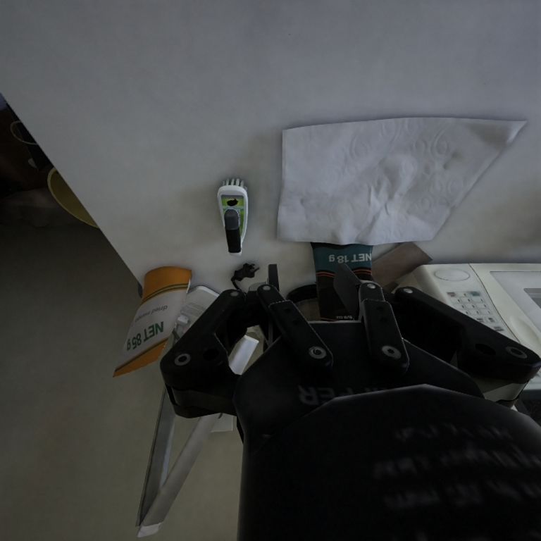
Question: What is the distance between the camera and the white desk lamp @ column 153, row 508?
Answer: 12.5 inches

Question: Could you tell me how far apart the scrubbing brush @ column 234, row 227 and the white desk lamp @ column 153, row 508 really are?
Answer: 17.0 inches

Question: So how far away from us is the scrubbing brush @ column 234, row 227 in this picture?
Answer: 10.7 inches

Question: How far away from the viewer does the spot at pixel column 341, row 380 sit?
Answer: 2.8 inches

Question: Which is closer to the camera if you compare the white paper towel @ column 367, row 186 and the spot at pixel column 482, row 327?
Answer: The spot at pixel column 482, row 327

